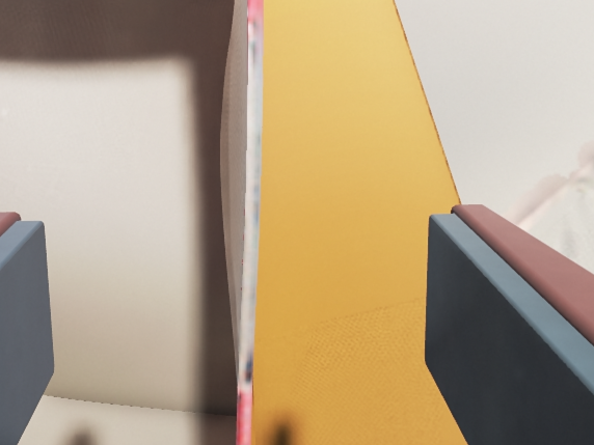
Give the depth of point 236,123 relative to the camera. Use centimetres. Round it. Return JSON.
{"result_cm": 20}
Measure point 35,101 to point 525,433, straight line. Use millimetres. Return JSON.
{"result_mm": 261}
